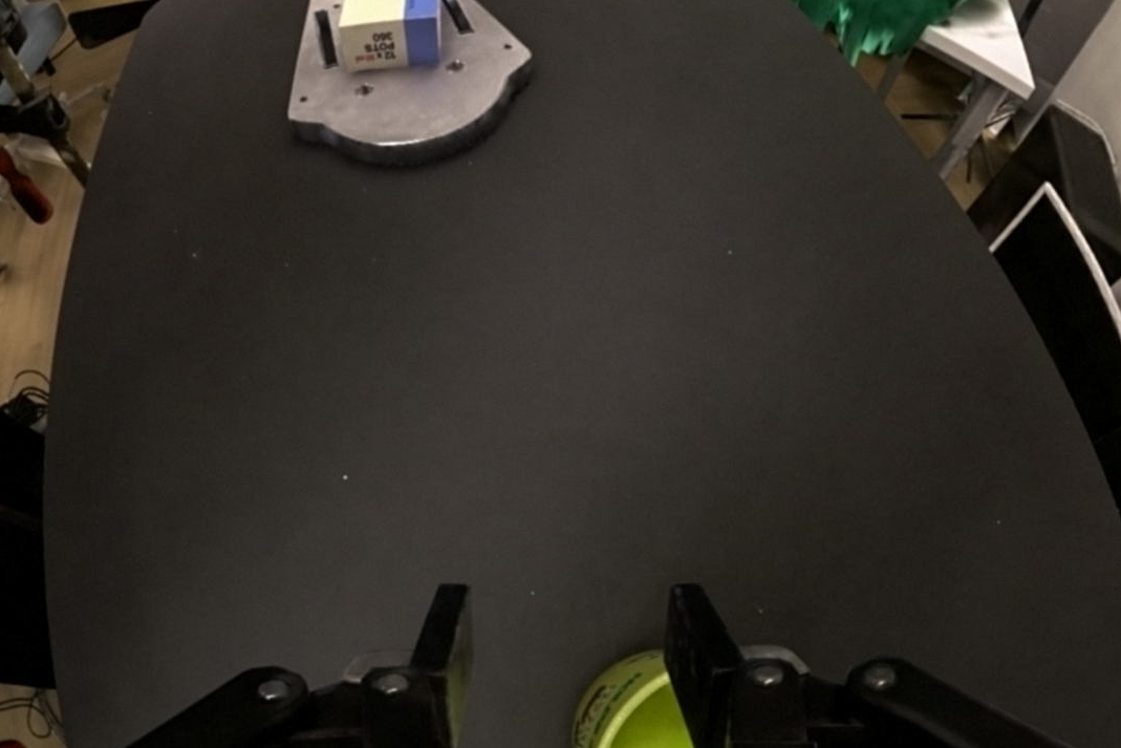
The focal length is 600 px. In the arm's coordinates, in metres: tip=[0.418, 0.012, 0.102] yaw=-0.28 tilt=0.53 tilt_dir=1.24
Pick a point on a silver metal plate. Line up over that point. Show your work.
Silver metal plate: pixel (321, 97)
Going straight down, the gripper lands at: (546, 620)
Gap right in the picture ≈ -0.167 m
Gap up in the picture ≈ 0.336 m
Picture right, in the arm's axes = (cos(yaw), sin(yaw)) = (cos(-0.28), sin(-0.28)) = (0.961, -0.276)
Picture up, in the arm's axes = (-sin(yaw), cos(yaw)) = (0.276, 0.961)
Move = gap right · picture right + gap up · picture up = -0.167 · (0.961, -0.276) + 0.336 · (0.276, 0.961) = (-0.068, 0.369) m
Goal = tip + move = (0.418, 0.012) + (-0.068, 0.369) = (0.350, 0.381) m
Length of the move = √((-0.068)² + 0.369²) = 0.375 m
Already lined up (within 0.02 m)? 0.375 ≥ 0.02, so no
